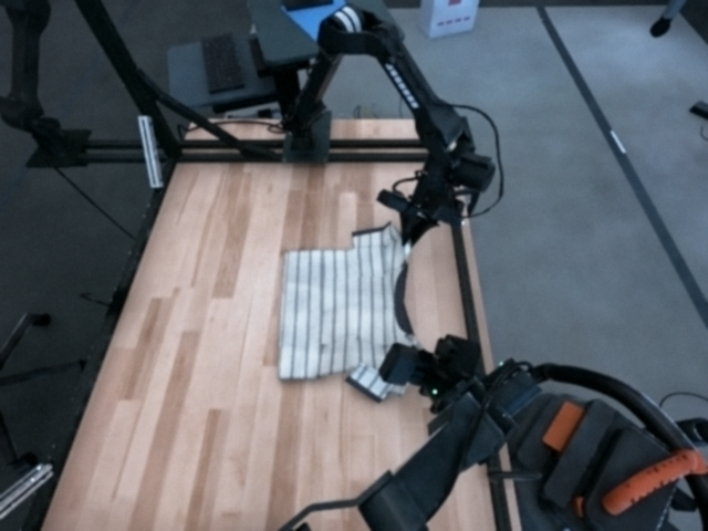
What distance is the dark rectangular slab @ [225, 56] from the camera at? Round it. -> 1.5 meters.
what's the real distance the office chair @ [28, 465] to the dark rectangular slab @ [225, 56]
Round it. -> 1.7 meters.
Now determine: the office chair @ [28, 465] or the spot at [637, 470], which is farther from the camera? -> The office chair @ [28, 465].
